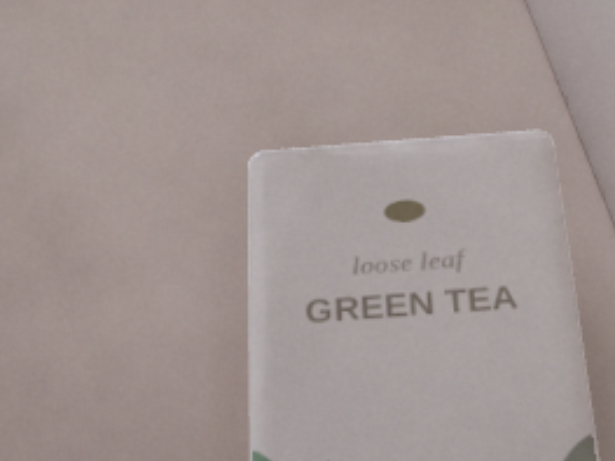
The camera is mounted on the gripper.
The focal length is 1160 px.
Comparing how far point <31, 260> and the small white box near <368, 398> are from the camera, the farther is point <31, 260>.
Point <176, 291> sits 28.6 centimetres from the camera.
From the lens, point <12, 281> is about 29.3 centimetres away.
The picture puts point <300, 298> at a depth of 19.9 centimetres.
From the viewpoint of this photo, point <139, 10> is 32.9 centimetres away.
